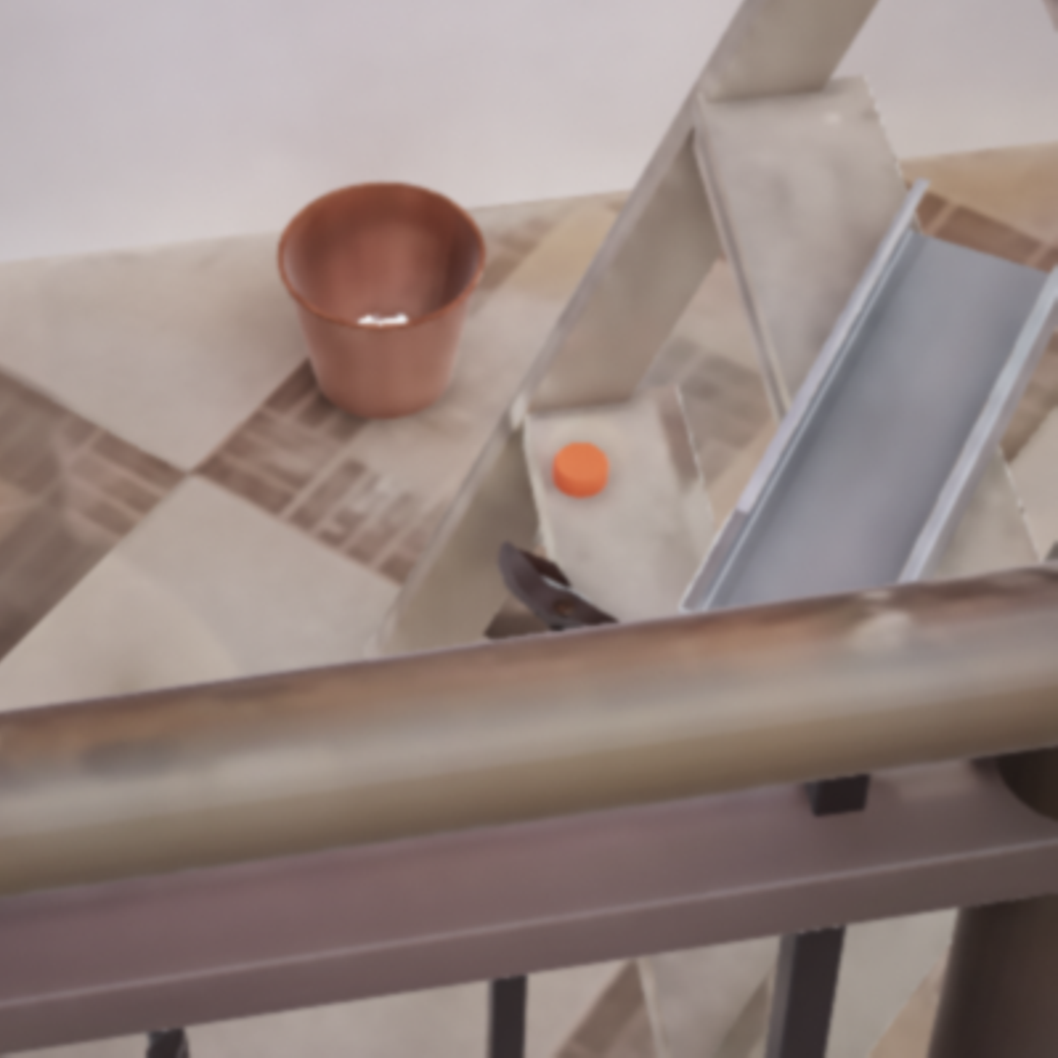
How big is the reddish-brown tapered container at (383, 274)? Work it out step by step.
True size ≈ 14.6 cm
Edge pixels: (381, 182), (381, 418)
Size in the image = 418 − 182 = 236 px
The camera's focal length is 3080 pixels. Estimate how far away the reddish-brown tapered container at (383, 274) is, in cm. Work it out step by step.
Distance from the camera = focal length × true size ÷ size in the image = 3080 × 14.6 ÷ 236 = 190.5 cm
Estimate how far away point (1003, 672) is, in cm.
81.2
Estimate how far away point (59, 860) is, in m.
0.807
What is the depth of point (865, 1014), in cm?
126.5
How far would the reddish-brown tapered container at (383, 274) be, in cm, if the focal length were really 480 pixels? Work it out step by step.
Distance from the camera = focal length × true size ÷ size in the image = 480 × 14.6 ÷ 236 = 29.7 cm
